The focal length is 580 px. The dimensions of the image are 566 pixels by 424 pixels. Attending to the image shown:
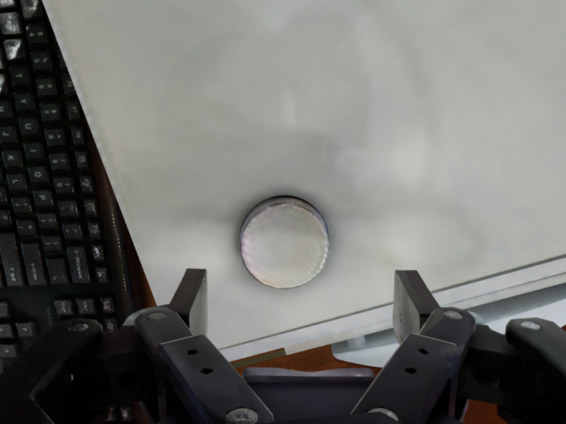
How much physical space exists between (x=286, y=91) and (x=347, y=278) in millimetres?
96

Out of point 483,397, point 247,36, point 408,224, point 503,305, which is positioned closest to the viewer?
point 483,397

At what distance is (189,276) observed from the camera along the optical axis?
0.623ft

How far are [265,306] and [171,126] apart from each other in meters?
0.10

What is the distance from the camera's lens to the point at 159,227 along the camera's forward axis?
0.28 m

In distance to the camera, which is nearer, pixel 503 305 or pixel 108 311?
pixel 503 305

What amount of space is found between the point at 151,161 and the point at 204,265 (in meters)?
0.06

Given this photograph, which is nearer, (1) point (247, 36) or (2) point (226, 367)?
(2) point (226, 367)

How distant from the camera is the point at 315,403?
12.1 centimetres

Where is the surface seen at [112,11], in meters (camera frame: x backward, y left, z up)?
(-0.252, 0.074, 0.087)

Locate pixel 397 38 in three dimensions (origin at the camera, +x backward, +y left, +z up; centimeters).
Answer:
(-25.6, -5.1, 7.7)

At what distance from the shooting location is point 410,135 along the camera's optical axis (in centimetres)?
26.7

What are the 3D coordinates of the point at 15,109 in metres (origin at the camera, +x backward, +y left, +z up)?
(-0.449, 0.206, 0.079)

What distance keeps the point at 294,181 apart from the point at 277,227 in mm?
24

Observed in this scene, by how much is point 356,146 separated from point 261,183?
0.05m

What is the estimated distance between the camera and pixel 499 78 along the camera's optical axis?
261 millimetres

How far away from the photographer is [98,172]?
1.496 feet

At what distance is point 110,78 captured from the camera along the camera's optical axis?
259 mm

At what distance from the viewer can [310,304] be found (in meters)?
0.29

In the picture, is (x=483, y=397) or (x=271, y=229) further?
(x=271, y=229)

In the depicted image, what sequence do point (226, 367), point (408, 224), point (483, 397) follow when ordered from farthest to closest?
point (408, 224) → point (483, 397) → point (226, 367)

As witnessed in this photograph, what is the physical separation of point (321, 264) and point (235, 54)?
0.10 m

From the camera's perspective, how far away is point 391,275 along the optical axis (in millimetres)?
285
